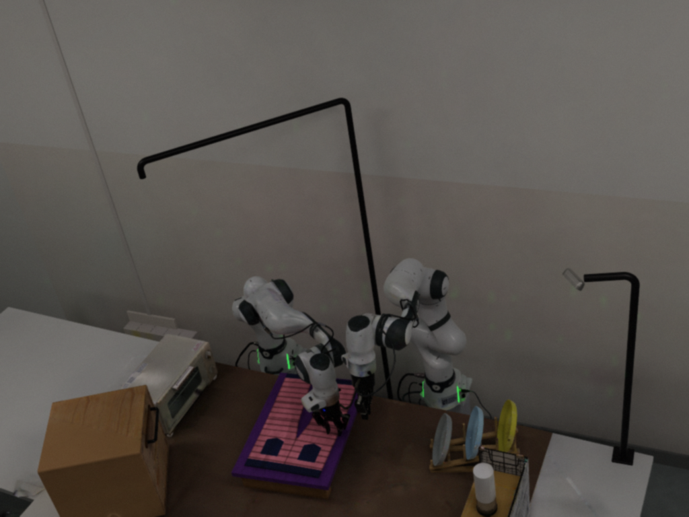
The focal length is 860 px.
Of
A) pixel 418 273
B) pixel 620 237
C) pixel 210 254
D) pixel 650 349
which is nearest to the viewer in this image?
pixel 418 273

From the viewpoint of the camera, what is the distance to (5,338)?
4.019 m

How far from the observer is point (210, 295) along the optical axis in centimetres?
438.2

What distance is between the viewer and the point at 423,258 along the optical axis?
3.696m

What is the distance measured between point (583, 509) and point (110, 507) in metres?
1.601

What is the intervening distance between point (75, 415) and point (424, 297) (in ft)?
4.278

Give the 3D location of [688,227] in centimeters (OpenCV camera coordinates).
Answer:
(125.3, -11.1, 312.6)

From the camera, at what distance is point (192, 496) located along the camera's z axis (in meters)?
3.085

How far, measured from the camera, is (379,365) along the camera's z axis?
4200mm

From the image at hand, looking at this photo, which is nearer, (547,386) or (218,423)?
(218,423)

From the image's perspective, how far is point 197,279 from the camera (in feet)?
14.277

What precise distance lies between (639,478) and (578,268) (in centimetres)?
87.9

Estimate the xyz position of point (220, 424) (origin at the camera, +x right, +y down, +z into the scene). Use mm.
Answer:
(-486, 649, 3361)

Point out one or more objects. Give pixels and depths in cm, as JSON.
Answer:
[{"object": "blue plate", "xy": [478, 414], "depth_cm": 300.8}, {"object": "yellow plate", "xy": [503, 431], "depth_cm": 300.3}, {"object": "purple platform", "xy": [271, 476], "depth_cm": 298.5}, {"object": "grey plate", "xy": [440, 444], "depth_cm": 305.4}, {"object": "wooden drawer cabinet", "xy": [105, 468], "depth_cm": 286.2}, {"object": "white cylinder", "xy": [489, 493], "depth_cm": 259.2}]

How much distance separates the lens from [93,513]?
297.7 cm

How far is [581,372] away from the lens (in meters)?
3.725

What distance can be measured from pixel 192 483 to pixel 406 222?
1360 millimetres

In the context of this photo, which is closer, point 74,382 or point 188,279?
point 74,382
